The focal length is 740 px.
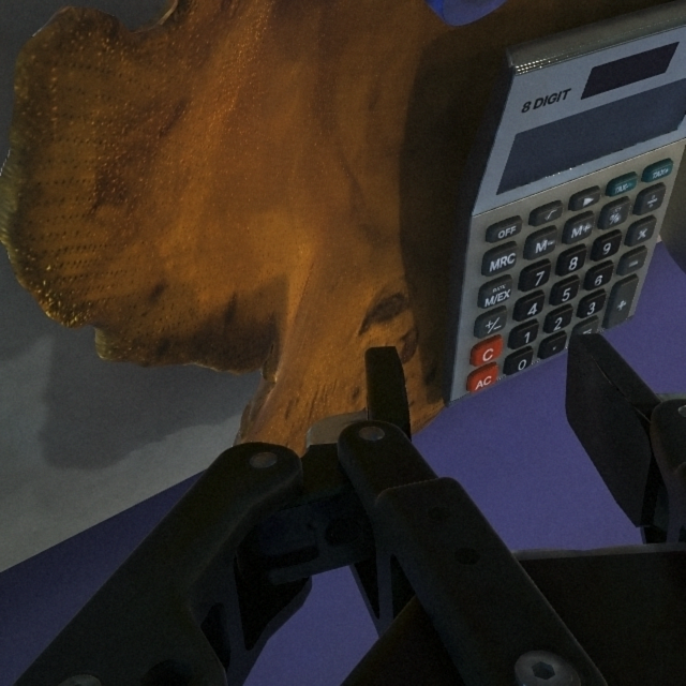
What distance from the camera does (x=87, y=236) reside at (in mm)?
102

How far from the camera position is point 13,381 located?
0.628 feet

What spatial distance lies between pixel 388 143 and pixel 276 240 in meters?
0.064

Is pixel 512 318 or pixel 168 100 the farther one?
pixel 512 318

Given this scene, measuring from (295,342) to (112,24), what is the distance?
0.124 m

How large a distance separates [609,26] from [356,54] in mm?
80

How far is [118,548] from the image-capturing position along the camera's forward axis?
11.89 inches

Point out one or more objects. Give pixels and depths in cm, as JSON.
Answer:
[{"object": "grey calculator", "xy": [542, 169], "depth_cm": 23.4}]

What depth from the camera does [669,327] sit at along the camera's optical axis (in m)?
0.563

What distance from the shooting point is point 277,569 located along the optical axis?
120 millimetres

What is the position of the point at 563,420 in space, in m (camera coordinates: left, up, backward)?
(-0.132, -0.047, -0.447)

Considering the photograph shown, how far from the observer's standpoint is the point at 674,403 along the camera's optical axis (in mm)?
126

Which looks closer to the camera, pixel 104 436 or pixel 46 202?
pixel 46 202

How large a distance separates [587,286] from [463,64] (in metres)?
0.109

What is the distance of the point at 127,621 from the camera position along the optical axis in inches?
3.44

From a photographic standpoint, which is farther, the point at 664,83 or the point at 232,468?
the point at 664,83

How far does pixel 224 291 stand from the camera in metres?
0.147

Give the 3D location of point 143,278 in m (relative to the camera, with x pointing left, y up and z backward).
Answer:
(0.033, 0.011, -0.122)
